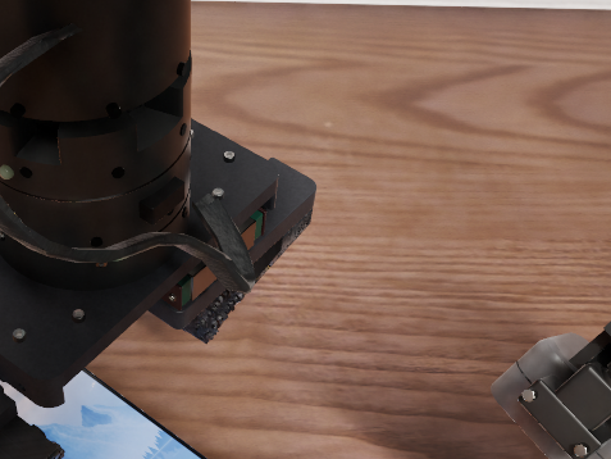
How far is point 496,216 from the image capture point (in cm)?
54.9

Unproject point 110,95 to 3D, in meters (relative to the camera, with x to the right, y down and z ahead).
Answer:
(-0.043, -0.030, 0.220)

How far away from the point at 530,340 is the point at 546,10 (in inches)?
11.93

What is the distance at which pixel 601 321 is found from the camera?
0.505 m

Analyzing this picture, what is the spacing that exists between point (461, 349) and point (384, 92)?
19.7cm

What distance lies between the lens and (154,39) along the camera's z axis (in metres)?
0.218

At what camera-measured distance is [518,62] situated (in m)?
0.660

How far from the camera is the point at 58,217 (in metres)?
0.241

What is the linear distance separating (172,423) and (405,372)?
0.112 m

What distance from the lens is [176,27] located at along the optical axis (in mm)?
224

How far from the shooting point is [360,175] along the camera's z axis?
556 millimetres

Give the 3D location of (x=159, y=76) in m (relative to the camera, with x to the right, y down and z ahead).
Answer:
(-0.033, -0.034, 0.227)

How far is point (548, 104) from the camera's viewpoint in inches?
24.87

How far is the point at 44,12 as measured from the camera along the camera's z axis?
0.201 metres

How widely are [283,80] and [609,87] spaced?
0.671 ft

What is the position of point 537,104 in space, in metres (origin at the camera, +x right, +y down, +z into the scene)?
(0.137, -0.073, 0.630)
